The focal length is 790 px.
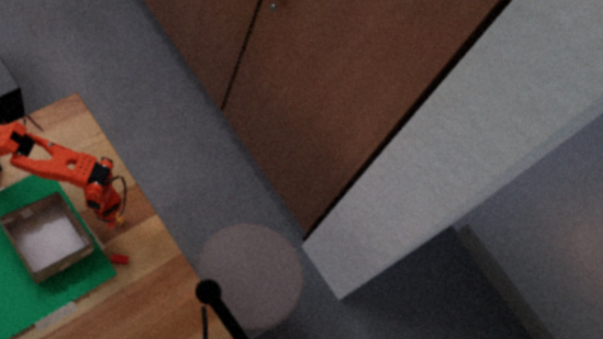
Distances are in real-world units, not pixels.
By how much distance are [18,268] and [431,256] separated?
4.517ft

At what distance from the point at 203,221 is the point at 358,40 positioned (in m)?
0.90

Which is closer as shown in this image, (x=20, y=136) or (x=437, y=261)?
(x=20, y=136)

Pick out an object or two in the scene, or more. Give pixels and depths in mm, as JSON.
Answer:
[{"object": "box", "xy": [47, 248], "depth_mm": 1416}]

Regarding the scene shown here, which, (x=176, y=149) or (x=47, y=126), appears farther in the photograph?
(x=176, y=149)

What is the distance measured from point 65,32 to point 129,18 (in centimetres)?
20.6

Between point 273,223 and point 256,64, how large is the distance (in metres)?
0.54

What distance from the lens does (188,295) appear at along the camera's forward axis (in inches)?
57.76

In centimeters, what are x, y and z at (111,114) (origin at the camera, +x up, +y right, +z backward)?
(16.7, -57.2, -234.8)

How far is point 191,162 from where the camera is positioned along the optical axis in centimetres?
235.3

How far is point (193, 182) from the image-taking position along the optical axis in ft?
7.65

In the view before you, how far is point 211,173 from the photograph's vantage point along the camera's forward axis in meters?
2.36

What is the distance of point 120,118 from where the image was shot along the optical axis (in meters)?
2.35

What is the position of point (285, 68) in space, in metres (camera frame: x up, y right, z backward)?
(0.240, -0.039, -1.898)

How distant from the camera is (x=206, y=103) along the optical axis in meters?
2.44

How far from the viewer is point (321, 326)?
7.424 ft

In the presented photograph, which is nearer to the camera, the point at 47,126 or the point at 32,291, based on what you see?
the point at 32,291

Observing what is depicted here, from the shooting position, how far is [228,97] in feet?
7.46
